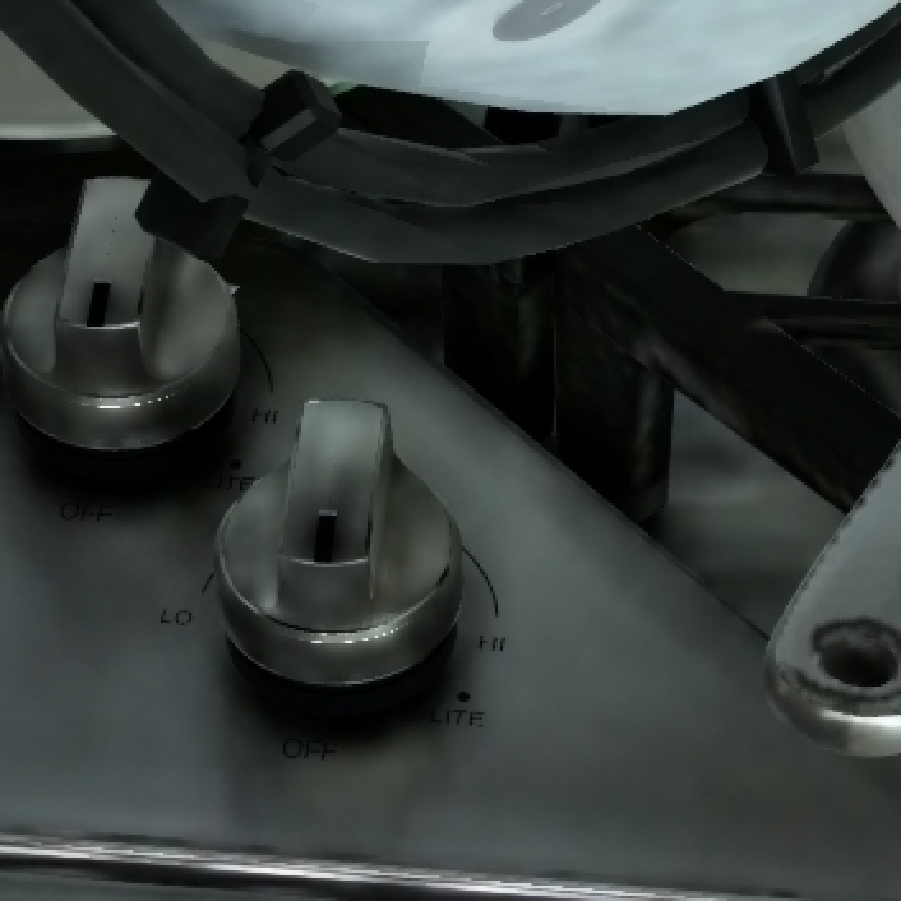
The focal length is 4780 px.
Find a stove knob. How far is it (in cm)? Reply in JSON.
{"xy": [113, 320], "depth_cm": 82.5}
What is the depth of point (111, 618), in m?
0.827
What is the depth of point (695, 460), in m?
0.903
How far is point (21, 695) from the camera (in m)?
0.815
